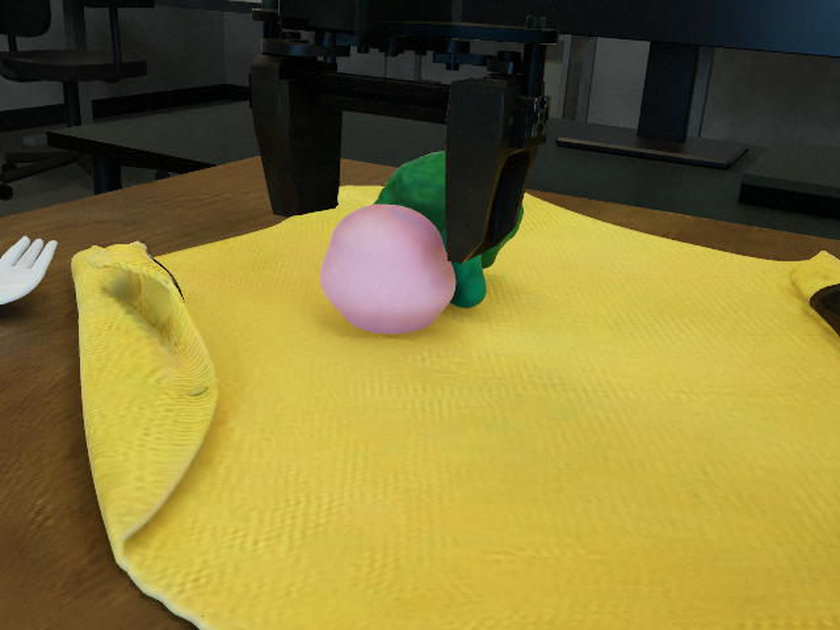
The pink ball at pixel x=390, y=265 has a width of 4.0 centimetres.
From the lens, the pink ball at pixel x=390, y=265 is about 25.6 centimetres away.
